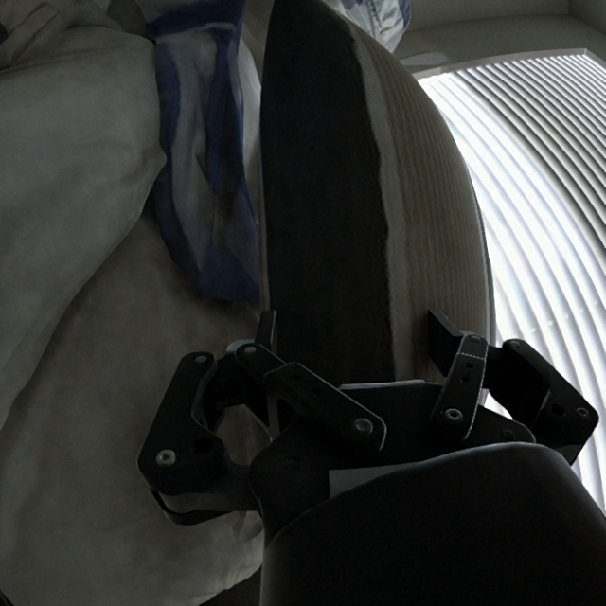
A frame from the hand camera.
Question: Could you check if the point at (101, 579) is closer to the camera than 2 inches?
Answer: No

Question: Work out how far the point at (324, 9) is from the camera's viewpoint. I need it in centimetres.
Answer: 15.8

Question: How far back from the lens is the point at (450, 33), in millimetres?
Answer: 920

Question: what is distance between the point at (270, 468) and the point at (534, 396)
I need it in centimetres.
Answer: 10.1

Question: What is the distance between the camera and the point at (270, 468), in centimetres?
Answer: 6.9

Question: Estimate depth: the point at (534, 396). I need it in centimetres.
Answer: 9.6

